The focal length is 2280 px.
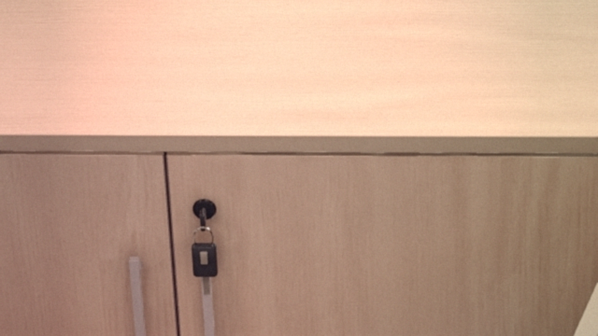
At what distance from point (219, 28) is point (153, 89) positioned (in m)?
0.128

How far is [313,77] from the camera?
2183mm

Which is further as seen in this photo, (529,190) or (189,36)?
(189,36)

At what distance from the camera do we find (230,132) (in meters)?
2.105

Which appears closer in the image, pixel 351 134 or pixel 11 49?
pixel 351 134

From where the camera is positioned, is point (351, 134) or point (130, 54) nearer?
point (351, 134)

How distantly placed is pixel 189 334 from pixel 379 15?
0.371 meters

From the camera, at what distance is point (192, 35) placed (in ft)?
7.405

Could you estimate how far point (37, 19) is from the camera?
7.532 ft

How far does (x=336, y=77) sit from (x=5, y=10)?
0.367 m

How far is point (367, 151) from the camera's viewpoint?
2.100 m

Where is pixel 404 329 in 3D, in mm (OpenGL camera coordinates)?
(102, -157, -2208)

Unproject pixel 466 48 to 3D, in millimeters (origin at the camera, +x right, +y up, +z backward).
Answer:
(163, 117, -2220)

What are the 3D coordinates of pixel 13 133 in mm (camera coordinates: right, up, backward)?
(-265, 32, -2116)

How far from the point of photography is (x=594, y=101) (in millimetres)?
2130

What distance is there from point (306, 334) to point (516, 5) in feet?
1.294

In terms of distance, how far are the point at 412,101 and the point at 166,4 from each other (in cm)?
31.4

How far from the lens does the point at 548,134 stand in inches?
82.03

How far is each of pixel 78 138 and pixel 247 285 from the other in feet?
0.729

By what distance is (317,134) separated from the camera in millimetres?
2096

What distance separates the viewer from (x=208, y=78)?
2187 millimetres
